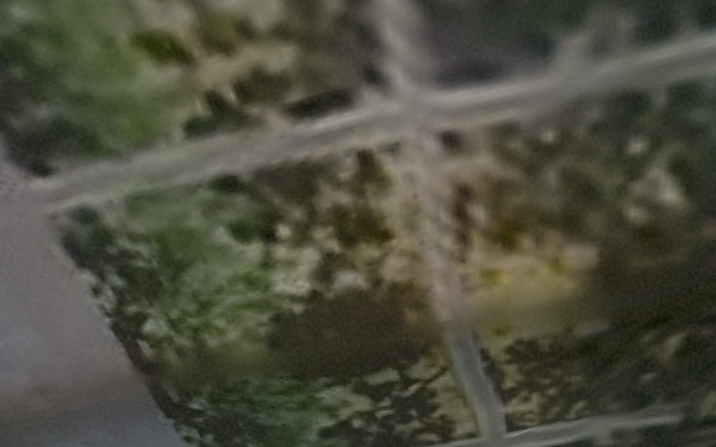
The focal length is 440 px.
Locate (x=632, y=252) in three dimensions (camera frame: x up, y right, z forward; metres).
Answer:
(-0.009, 0.092, 0.151)

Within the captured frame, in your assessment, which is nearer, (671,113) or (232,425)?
(671,113)

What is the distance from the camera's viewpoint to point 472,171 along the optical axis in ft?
0.463

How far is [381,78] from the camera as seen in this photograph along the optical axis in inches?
5.04

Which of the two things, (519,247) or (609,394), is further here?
(609,394)

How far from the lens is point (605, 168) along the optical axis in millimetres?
138

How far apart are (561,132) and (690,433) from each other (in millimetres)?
155

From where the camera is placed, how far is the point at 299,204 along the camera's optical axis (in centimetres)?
14.8

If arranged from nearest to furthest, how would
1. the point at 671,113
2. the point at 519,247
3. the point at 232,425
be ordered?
the point at 671,113
the point at 519,247
the point at 232,425

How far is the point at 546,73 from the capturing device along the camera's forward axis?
121mm

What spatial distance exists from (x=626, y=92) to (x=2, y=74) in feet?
0.592

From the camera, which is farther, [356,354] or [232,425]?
[232,425]

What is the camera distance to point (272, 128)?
138 millimetres

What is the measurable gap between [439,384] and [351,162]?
0.323ft

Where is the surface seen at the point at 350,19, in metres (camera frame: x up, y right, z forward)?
(0.057, -0.002, 0.119)

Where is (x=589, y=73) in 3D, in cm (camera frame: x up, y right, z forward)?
(4.2, 6.4, 12.0)

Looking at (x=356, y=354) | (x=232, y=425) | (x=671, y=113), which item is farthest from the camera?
(x=232, y=425)

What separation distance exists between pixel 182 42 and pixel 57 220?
0.078 meters

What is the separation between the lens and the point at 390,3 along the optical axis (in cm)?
11.6

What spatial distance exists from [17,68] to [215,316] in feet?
0.334

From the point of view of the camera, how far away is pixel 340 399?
0.187 m

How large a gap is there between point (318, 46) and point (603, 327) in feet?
0.459

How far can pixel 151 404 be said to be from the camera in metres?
0.193
